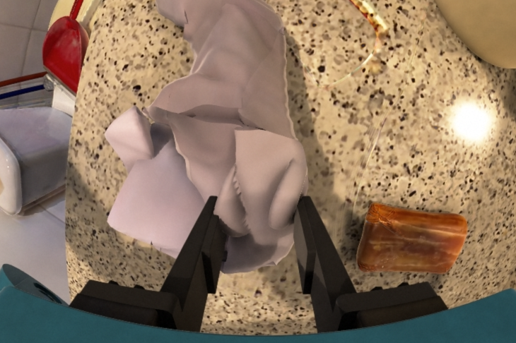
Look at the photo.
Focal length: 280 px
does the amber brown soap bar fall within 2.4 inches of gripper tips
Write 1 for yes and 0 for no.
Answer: 0
